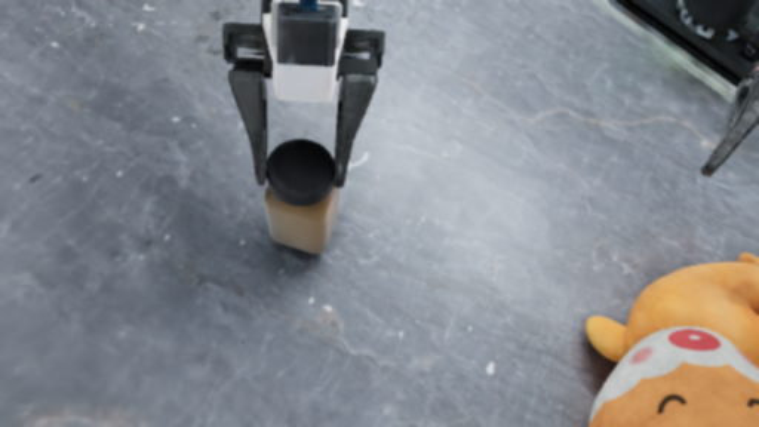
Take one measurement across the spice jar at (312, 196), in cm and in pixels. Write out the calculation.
True span ≈ 5.6 cm
Edges: (263, 196), (339, 196)
Span in pixels = 339 - 263 = 76 px
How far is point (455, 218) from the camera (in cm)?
60.7
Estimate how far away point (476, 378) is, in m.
0.541
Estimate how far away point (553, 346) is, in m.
0.560
